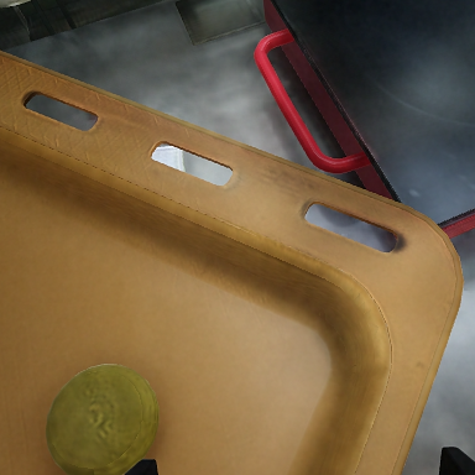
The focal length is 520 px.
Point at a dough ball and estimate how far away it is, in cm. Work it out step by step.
Pixel: (116, 437)
Edges: (47, 419), (159, 419)
Size in the image = 159 − 47 = 112 px
Physical size ≈ 3.7 cm
Depth = focal length × physical size / size in the image = 520 × 3.7 / 112 = 17.2 cm
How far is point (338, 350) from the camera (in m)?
0.199
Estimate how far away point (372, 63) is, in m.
0.369
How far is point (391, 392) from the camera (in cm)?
17.2
